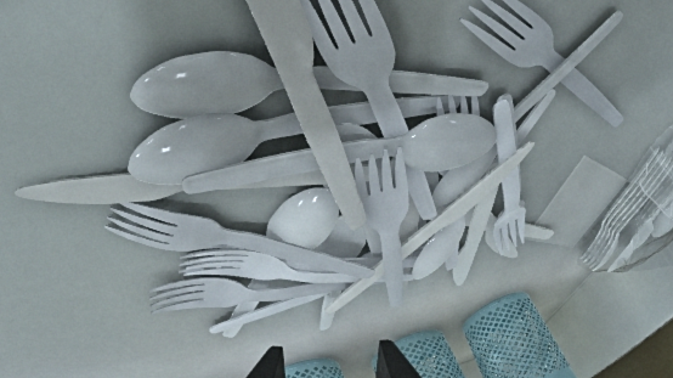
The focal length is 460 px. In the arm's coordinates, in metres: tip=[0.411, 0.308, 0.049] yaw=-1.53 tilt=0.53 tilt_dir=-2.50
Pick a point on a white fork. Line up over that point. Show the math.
White fork: at (365, 57)
Going straight down, the gripper lands at: (246, 106)
Offset right in the picture ≈ 0.045 m
Offset up in the picture ≈ 0.017 m
Picture right, in the arm's axes = (cos(yaw), sin(yaw)) = (cos(-1.53), sin(-1.53)) = (0.041, -0.999)
Picture up, in the arm's axes = (-sin(yaw), cos(yaw)) = (0.999, 0.041)
Move = offset right × picture right + offset up × picture up = 0.045 × (0.041, -0.999) + 0.017 × (0.999, 0.041) = (0.019, -0.044) m
New position = tip + move = (0.411, 0.308) + (0.019, -0.044) = (0.430, 0.264) m
Distance to move = √(0.019² + (-0.044)²) = 0.048 m
Already lined up (within 0.02 m)? 0.048 ≥ 0.02, so no
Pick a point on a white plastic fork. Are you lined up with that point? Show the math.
White plastic fork: at (256, 268)
Going straight down, the gripper lands at: (246, 106)
Offset right in the picture ≈ -0.010 m (measured parallel to the ground, though from here the point appears right of the landing spot)
Offset up in the picture ≈ -0.107 m
Picture right, in the arm's axes = (cos(yaw), sin(yaw)) = (cos(-1.53), sin(-1.53)) = (0.041, -0.999)
Picture up, in the arm's axes = (-sin(yaw), cos(yaw)) = (0.999, 0.041)
Move = offset right × picture right + offset up × picture up = -0.010 × (0.041, -0.999) + (-0.107) × (0.999, 0.041) = (-0.107, 0.006) m
New position = tip + move = (0.411, 0.308) + (-0.107, 0.006) = (0.304, 0.314) m
Distance to move = √((-0.107)² + 0.006²) = 0.107 m
Lined up (within 0.02 m)? 0.107 ≥ 0.02, so no
